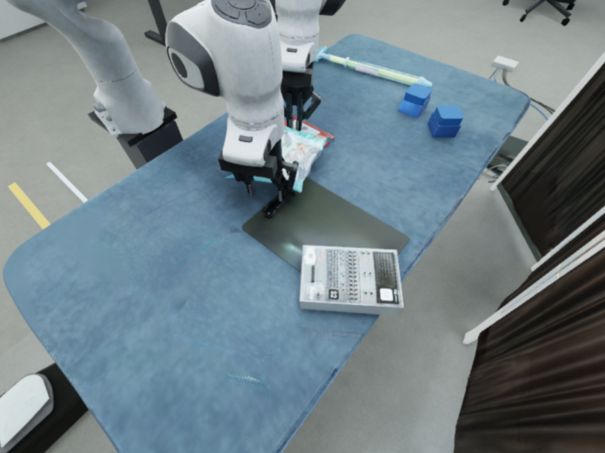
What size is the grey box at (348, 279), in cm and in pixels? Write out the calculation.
Real size: about 18.7 cm
Edge pixels: (300, 277), (400, 283)
Size in pixels = sqrt((400 - 300)^2 + (283 - 277)^2) = 100 px
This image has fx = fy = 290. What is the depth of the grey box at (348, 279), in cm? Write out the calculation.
Depth = focal length * real size / size in pixels = 290 * 18.7 / 100 = 54.2 cm
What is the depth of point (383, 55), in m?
1.038
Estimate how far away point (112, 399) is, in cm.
48.6
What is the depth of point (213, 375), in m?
0.503
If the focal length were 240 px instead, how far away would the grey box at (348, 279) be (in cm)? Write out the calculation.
Depth = focal length * real size / size in pixels = 240 * 18.7 / 100 = 44.9 cm
